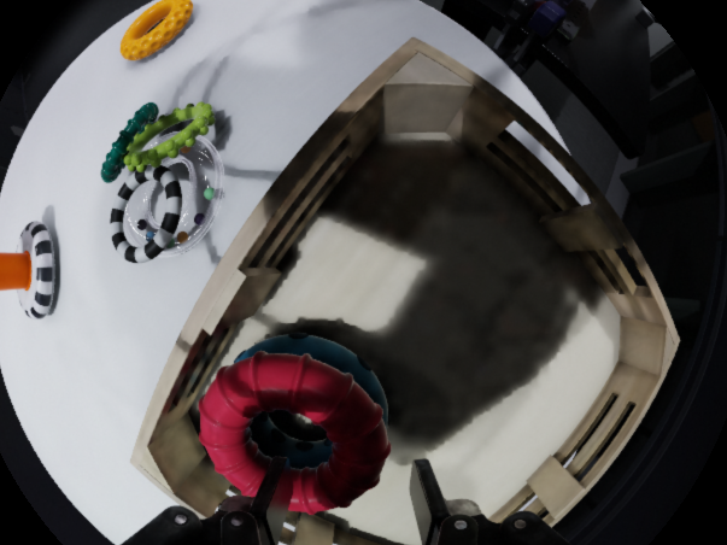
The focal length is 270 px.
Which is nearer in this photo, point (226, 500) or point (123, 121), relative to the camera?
point (226, 500)

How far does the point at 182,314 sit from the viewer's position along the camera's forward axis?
152 millimetres

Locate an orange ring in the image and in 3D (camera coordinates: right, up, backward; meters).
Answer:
[164,36], at (-0.176, 0.215, -0.132)

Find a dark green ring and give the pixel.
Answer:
(127,138)

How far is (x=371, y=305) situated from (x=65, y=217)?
0.303m

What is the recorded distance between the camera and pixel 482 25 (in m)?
0.273

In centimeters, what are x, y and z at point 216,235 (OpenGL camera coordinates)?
(-9.1, 2.3, -15.1)

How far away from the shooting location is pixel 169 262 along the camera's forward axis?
15.1 centimetres

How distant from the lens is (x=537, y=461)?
156 millimetres

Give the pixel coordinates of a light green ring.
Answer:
[189, 133]

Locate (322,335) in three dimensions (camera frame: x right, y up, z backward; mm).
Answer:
(-23, -36, -150)

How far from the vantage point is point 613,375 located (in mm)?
152

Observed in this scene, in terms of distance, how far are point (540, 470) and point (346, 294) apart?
220mm

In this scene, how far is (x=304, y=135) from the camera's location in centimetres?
15.1

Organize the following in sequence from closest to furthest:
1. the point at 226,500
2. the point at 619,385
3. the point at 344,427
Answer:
the point at 226,500 < the point at 344,427 < the point at 619,385

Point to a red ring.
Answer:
[238,387]

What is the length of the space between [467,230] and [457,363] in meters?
0.079

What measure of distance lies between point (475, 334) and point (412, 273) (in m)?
0.054

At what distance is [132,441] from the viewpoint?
0.502ft

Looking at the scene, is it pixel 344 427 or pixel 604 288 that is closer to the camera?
pixel 344 427

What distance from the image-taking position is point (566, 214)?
0.406 feet

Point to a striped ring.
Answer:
[119,246]
